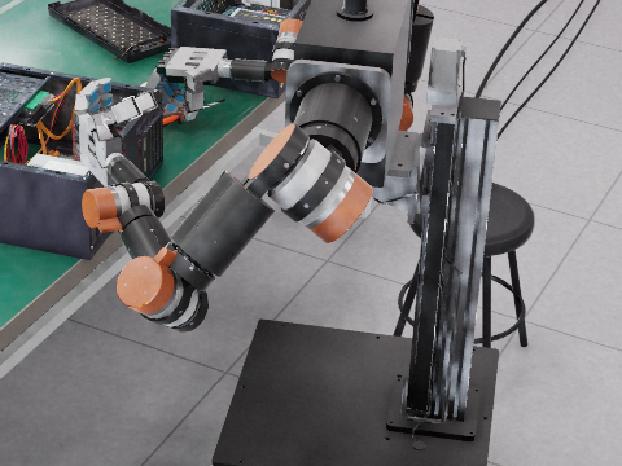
the stool near (x=508, y=234) distance from lens (m)	3.8
the spot at pixel (x=232, y=244) vs the spot at pixel (x=298, y=224) farther	spot at pixel (x=298, y=224)
deeper of the spot at pixel (x=385, y=192) and the spot at pixel (x=235, y=339)	spot at pixel (x=235, y=339)
estimated depth of the spot at pixel (x=344, y=418) (m)	3.4
camera-to-spot at pixel (x=423, y=273) distance (m)	3.1
spatial distance the stool near (x=508, y=234) to the spot at pixel (x=298, y=224) (m)	1.0
spatial distance the spot at pixel (x=232, y=244) to the spot at pixel (x=385, y=192) (m)	0.6
the spot at pixel (x=429, y=448) distance from viewpoint (m)	3.3
